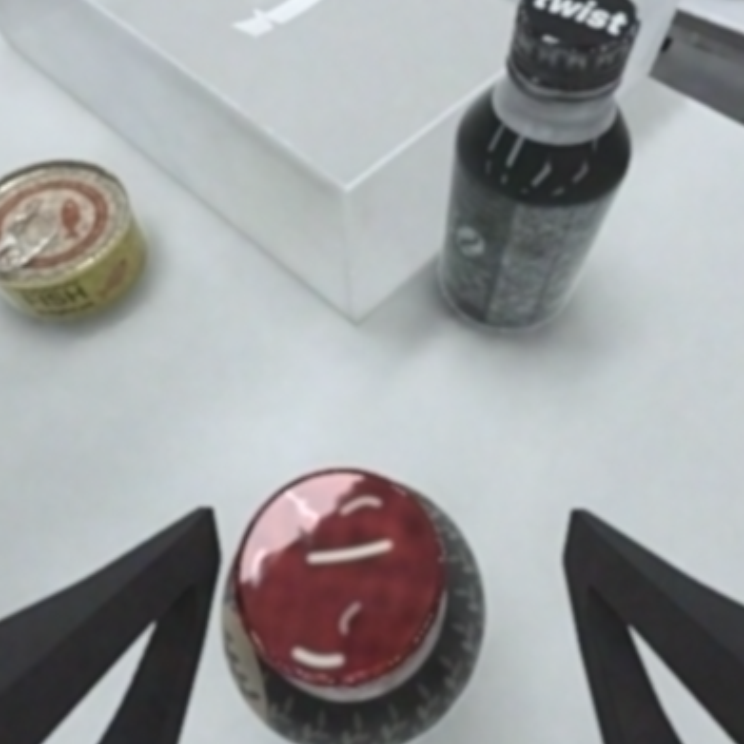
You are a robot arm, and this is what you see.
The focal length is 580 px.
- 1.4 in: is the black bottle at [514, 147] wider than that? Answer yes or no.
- Yes
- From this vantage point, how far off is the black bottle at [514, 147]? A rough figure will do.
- Roughly 8 in
